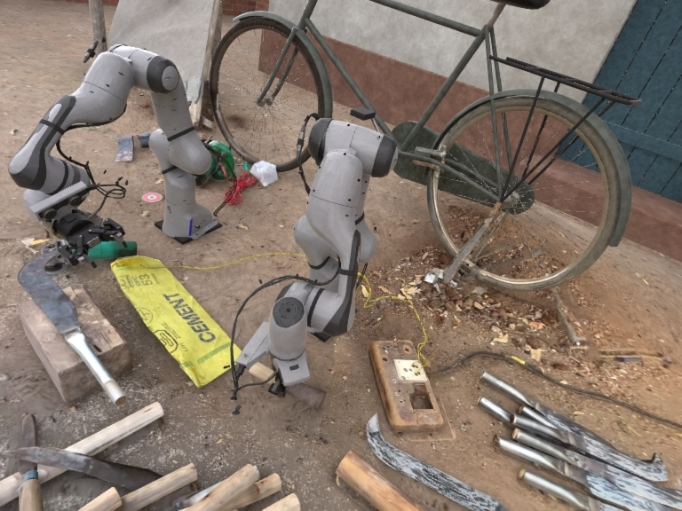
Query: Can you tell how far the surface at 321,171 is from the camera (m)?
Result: About 0.886m.
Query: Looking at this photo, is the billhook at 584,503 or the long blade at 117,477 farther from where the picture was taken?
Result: The billhook.
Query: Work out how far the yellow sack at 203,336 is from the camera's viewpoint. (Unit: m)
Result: About 1.220m.
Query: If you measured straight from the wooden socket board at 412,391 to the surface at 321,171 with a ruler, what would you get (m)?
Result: About 0.712m.
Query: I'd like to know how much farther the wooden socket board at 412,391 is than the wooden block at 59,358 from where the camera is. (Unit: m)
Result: About 0.240m.
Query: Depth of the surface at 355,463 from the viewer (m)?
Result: About 0.959m.
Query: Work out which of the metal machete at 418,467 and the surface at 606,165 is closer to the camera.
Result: The metal machete at 418,467.
